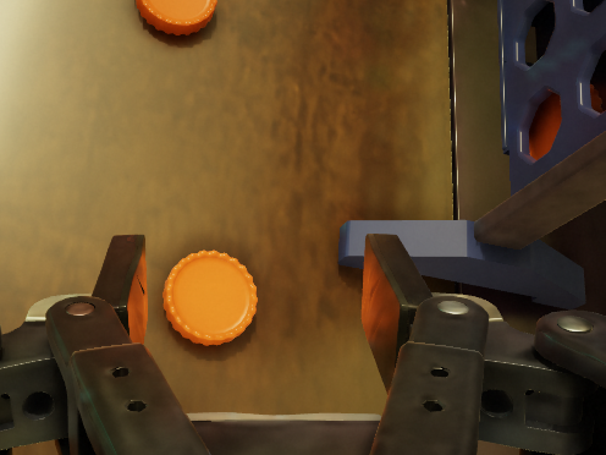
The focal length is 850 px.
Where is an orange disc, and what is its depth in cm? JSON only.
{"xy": [204, 308], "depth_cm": 28.2}
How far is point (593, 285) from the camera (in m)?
0.335
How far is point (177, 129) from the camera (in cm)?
31.2
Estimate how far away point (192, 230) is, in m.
0.298
